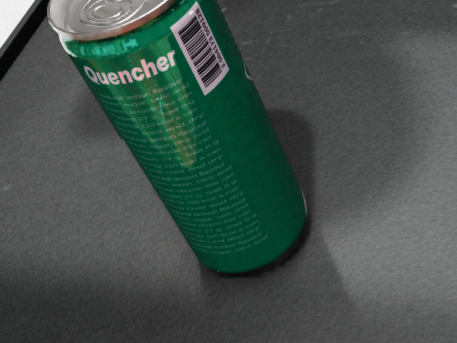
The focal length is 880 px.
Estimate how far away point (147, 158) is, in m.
0.307
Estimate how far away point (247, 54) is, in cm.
46.0
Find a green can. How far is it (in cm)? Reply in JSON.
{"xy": [134, 33], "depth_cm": 26.8}
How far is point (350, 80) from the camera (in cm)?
42.1
